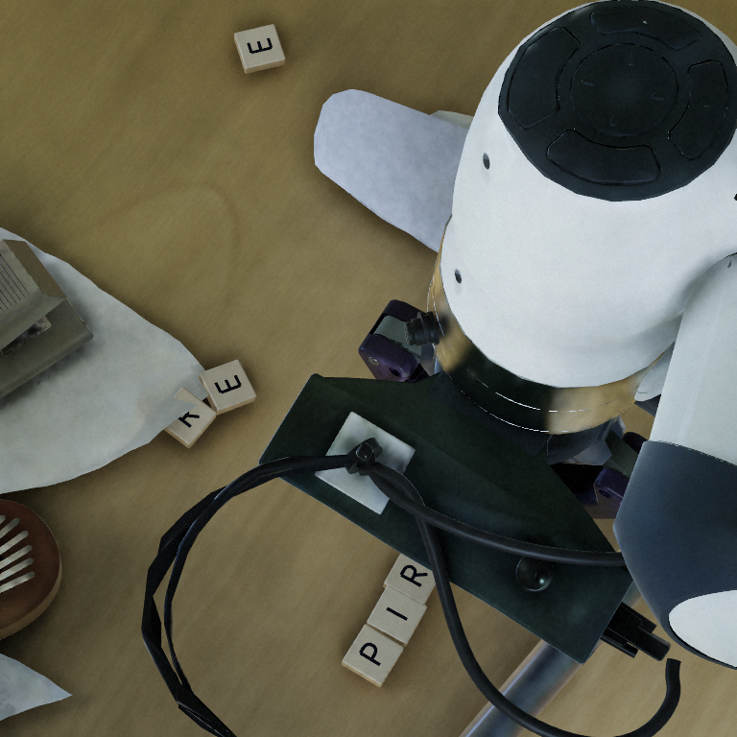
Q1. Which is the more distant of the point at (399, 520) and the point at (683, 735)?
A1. the point at (683, 735)

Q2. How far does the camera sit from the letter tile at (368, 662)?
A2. about 40.5 in

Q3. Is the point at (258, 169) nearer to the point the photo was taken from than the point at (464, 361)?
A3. no

